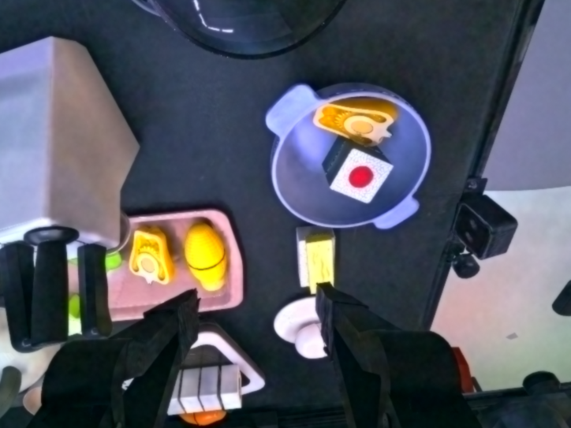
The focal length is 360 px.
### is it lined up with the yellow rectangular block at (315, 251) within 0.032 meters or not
no

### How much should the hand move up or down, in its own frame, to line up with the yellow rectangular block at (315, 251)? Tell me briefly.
It's 0.043 meters down in the gripper's frame.

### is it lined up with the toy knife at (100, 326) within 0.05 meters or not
no

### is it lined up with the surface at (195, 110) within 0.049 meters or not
no

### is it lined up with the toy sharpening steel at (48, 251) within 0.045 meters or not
no

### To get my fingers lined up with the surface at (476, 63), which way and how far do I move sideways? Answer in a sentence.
Measured left/right from the fingertips, the surface at (476, 63) sits 0.171 meters right.

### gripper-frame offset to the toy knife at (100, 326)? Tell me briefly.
Move 0.090 meters left, 0.028 meters down and 0.023 meters forward.

